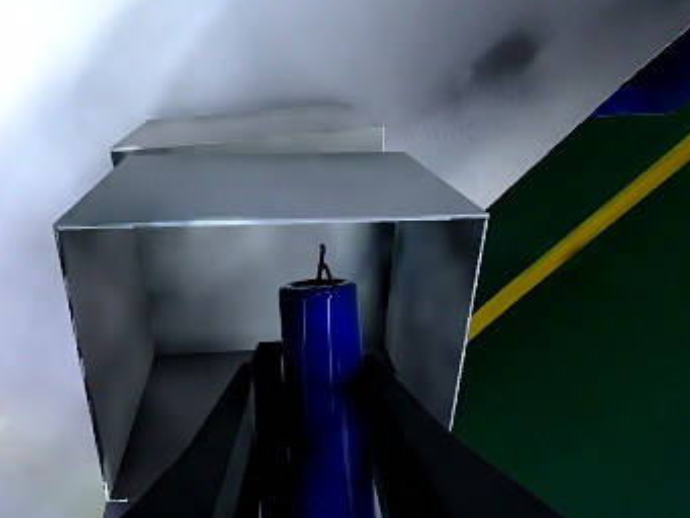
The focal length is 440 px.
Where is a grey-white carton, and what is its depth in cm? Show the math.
Pixel: (316, 128)
Opposite edges: (117, 142), (384, 126)
Apparent size = √((384 − 117)² + (142 − 126)²) = 267 px
Actual size ≈ 10.4 cm
Distance from the camera = focal length × actual size / apparent size = 440 × 10.4 / 267 = 17.1 cm
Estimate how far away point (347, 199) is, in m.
0.12
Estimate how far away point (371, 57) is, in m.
0.22
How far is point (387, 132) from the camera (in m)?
0.23
